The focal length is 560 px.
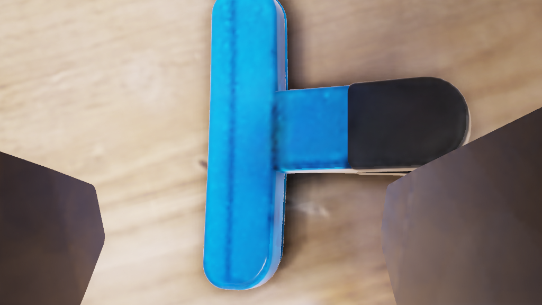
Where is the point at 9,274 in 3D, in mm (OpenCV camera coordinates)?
(-29, 14, 63)

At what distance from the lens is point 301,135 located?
0.135 meters

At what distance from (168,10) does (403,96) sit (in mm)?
74

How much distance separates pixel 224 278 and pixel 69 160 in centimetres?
5.5

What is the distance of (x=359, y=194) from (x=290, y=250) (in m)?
0.024

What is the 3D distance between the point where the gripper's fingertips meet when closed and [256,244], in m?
0.045

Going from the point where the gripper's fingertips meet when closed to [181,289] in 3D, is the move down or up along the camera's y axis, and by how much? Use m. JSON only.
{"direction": "down", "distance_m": 0.027}

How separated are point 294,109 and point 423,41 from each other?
49mm

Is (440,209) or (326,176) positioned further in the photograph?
(326,176)

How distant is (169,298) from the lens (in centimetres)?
14.9

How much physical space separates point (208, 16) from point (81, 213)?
0.091 meters

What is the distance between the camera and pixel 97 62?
0.518ft

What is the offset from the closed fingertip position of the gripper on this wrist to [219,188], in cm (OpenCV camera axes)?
(-0.8, 0.0, 4.9)

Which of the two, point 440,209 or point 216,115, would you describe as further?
point 216,115

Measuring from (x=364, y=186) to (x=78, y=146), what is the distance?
80 millimetres

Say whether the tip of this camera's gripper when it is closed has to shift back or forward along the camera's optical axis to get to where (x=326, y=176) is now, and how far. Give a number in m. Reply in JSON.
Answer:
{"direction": "forward", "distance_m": 0.061}

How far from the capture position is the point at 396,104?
12.6 centimetres

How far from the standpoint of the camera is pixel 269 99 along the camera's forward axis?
14.0 centimetres

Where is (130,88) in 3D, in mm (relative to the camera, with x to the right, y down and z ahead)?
(-40, -18, 157)

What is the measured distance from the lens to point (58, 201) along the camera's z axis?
0.245ft

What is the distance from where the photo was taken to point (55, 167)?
0.504 feet

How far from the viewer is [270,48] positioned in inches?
5.58

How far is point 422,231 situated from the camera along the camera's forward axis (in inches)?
2.77

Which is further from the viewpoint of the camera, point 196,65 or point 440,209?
point 196,65

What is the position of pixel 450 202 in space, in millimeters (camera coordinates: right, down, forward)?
(19, 5, 60)
